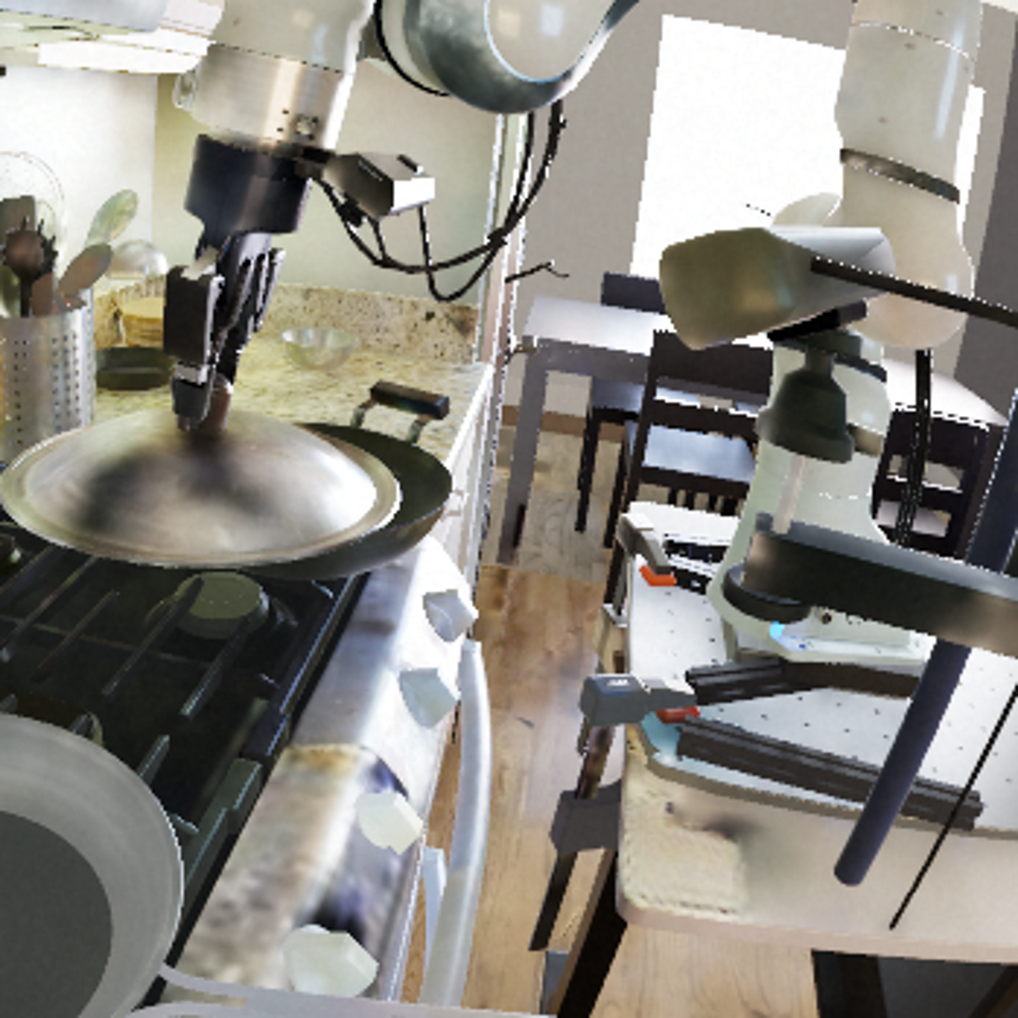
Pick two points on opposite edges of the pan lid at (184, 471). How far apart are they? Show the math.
Real span: about 26.9 cm
Endpoints: (6, 471), (390, 471)
Span in pixels = 390 - 6 = 384 px
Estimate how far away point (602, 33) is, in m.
0.428
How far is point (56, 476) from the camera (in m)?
0.542
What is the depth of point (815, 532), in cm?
32.2
